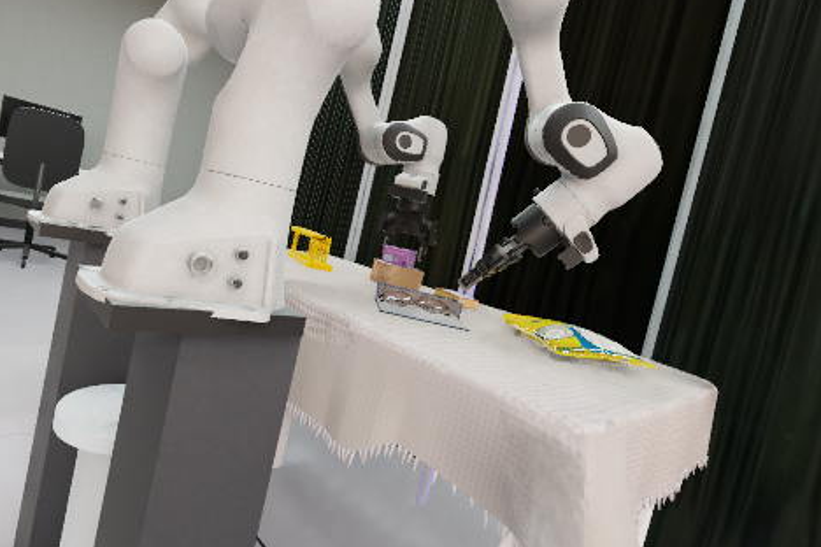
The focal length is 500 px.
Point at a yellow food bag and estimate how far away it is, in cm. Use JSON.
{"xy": [563, 335], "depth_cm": 82.0}
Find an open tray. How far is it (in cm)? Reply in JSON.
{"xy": [413, 293], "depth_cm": 96.3}
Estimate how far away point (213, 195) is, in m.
0.52
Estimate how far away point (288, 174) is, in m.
0.55
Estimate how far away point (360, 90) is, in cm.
118.6
